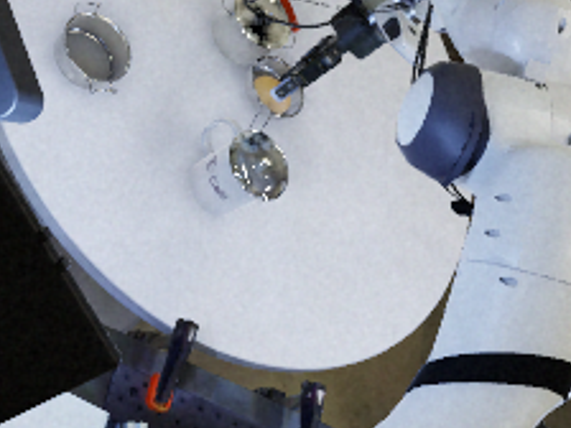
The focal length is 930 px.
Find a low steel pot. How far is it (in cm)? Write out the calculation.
Location: (95, 49)
Opposite edges: (58, 35), (127, 69)
Size in pixels = √((127 - 58)² + (69 - 35)²) = 77 px
True size ≈ 9.8 cm
Distance = focal length × true size / size in pixels = 930 × 9.8 / 77 = 118.4 cm
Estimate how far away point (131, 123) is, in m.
1.213
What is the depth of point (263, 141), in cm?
119.1
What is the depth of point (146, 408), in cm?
102.6
